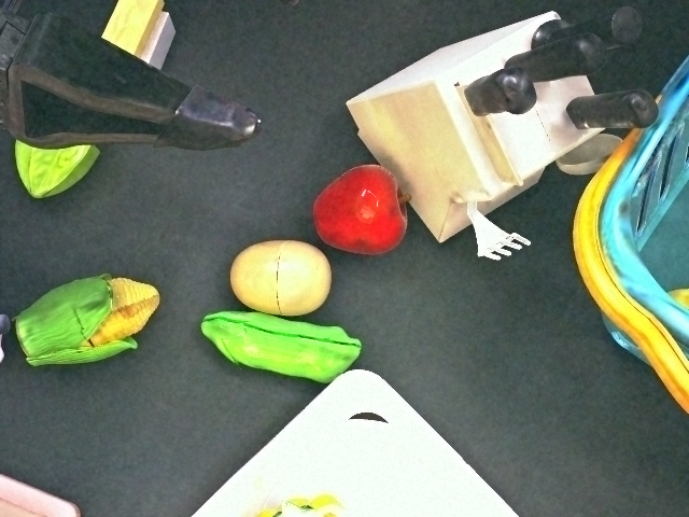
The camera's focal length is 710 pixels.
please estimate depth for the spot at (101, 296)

The distance between the lens and the spot at (101, 296) is 38.7 cm.

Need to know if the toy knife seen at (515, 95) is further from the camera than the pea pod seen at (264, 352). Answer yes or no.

No

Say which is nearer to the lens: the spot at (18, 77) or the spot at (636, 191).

Between the spot at (18, 77) and the spot at (636, 191), the lens is nearest to the spot at (18, 77).

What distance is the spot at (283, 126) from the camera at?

The camera's distance to the spot at (283, 126) comes out to 47.4 cm.

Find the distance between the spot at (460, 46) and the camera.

The camera is separated from the spot at (460, 46) by 40.5 cm.

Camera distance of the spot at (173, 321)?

The spot at (173, 321) appears at a camera distance of 42.9 cm.

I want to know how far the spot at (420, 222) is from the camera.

In camera coordinates, the spot at (420, 222) has a depth of 44.9 cm.

